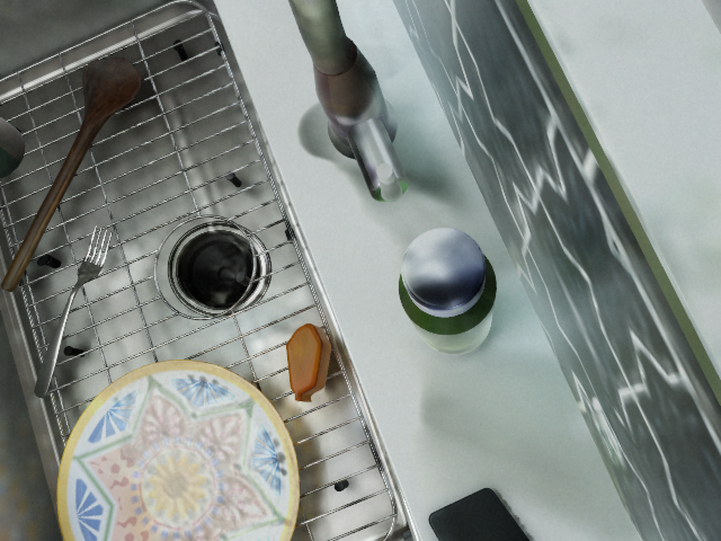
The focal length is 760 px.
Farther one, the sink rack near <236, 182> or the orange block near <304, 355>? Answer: The sink rack, it's more distant.
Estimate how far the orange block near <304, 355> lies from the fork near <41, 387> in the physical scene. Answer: They're about 0.317 m apart.
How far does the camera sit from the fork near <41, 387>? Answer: Depth: 0.859 m.
